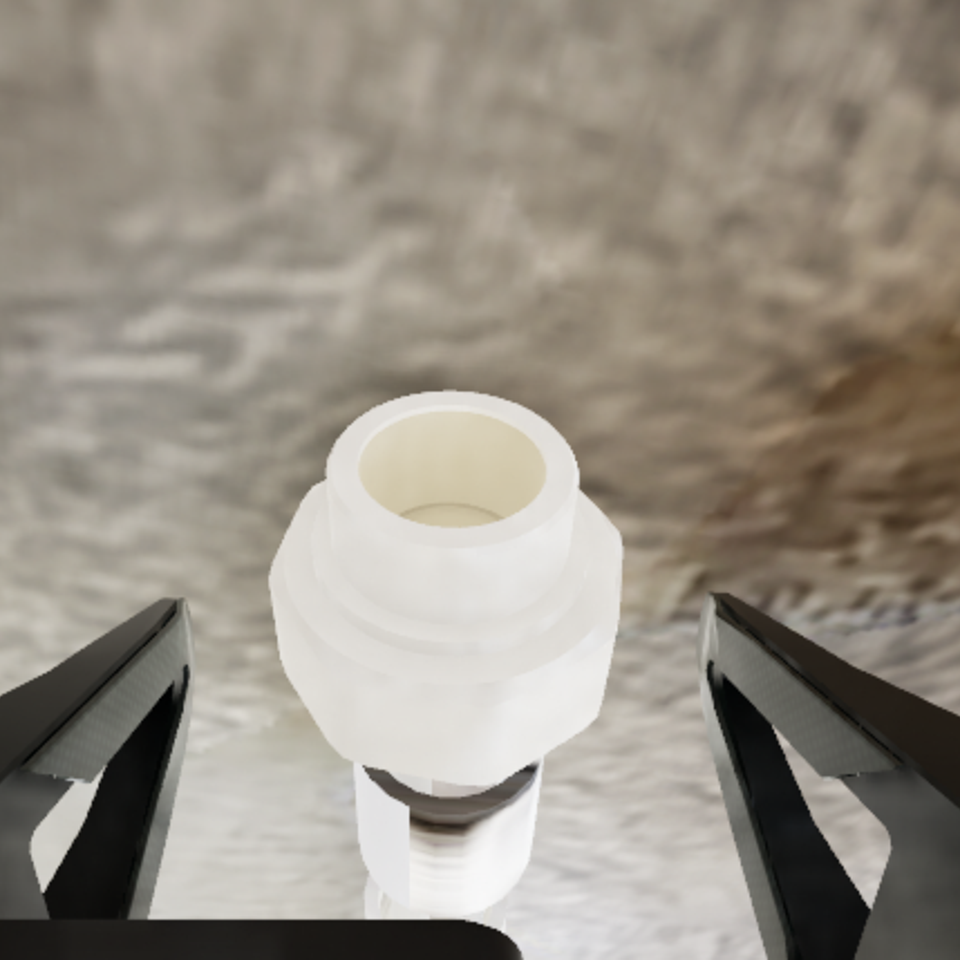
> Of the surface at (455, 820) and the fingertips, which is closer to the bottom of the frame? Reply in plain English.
The surface at (455, 820) is closer to the bottom edge than the fingertips.
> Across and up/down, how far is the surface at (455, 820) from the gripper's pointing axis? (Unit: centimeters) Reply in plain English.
To line the gripper up with the surface at (455, 820) in its own frame, it should move 0.2 centimeters to the right and 5.6 centimeters down.
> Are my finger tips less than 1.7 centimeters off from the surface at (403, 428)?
No.
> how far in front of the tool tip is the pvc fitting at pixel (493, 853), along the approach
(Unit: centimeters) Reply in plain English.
The axial distance from the jaws to the pvc fitting at pixel (493, 853) is 1.4 centimeters.
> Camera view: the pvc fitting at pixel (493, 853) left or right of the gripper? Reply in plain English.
Compared with the jaws, the pvc fitting at pixel (493, 853) is off to the right.
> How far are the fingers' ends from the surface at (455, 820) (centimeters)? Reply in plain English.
The surface at (455, 820) sits 5.7 centimeters from the gripper's fingertips.
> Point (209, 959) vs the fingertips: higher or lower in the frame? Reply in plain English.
Point (209, 959) is lower in the frame.
